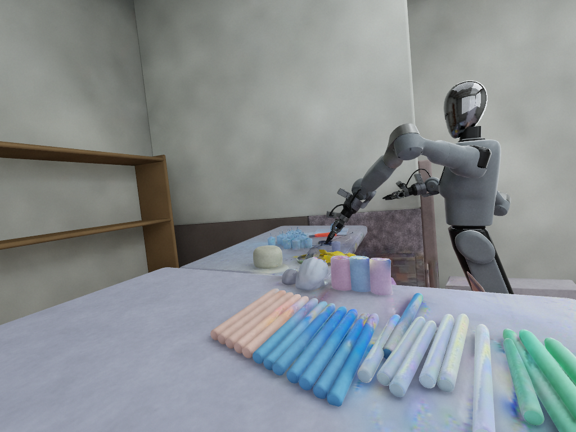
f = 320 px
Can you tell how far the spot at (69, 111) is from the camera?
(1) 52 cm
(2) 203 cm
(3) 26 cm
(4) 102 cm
(2)
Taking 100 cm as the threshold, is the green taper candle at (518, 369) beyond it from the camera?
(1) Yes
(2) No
(2)
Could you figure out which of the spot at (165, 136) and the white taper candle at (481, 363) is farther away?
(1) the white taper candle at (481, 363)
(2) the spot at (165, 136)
(2)
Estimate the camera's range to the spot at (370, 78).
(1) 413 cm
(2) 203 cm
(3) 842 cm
(2)
